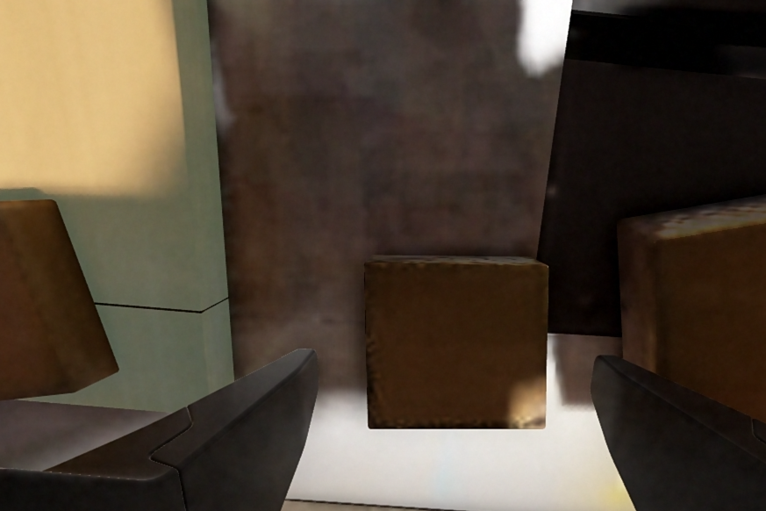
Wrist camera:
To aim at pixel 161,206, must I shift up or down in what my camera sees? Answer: up
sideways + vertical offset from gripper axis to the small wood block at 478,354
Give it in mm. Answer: 6 right, 1 up
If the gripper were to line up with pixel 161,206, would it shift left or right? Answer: left
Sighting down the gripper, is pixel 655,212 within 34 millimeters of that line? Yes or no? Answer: no
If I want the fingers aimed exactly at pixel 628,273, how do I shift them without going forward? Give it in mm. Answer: 45 right, 19 up
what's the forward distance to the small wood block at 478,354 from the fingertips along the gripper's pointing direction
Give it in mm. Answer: 7
